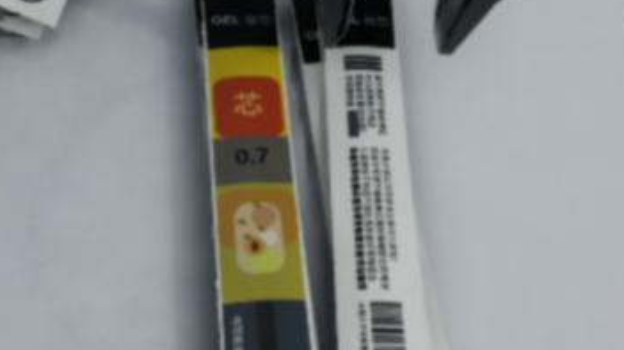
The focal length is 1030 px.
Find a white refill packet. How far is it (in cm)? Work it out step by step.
Position in the image: (386, 336)
Opposite edges: (332, 213), (412, 209)
Span in the image = sqrt((412 - 332)^2 + (213 - 209)^2) = 80 px
Real span: about 2.5 cm
Depth = focal length * real span / span in the image = 1030 * 2.5 / 80 = 32.2 cm
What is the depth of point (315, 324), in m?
0.31
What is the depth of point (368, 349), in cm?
29.8
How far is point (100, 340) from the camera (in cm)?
30.2
